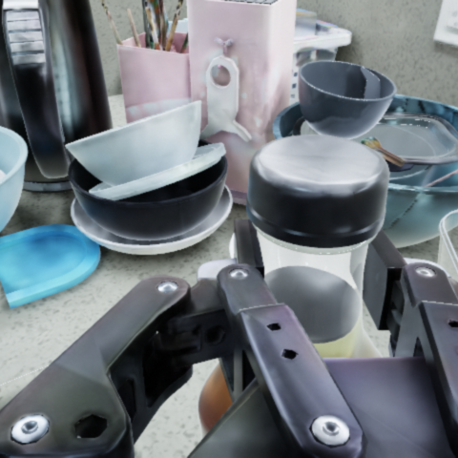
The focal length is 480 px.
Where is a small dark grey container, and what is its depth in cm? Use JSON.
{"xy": [351, 91], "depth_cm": 57.3}
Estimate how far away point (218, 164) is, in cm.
55.3
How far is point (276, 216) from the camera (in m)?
0.129
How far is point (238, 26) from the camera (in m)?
0.497
